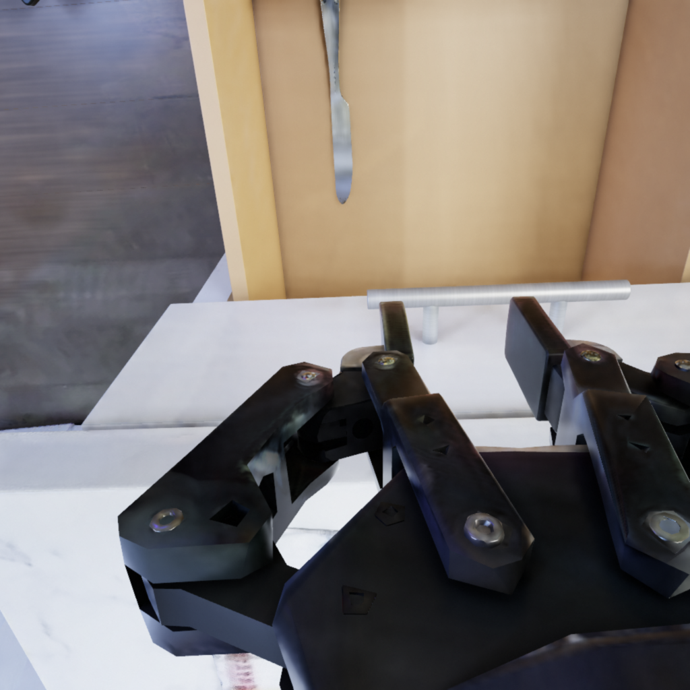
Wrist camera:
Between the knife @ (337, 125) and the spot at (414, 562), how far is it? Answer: roughly 21.4 in
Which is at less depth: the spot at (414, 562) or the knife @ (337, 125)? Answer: the spot at (414, 562)
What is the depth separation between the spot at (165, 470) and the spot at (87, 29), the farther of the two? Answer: roughly 28.0 in
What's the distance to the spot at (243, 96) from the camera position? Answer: roughly 17.9 in
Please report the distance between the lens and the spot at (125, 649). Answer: roughly 10.2 in
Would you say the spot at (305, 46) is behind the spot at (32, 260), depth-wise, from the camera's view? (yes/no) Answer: no
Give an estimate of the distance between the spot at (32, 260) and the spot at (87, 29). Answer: roughly 18.8 in
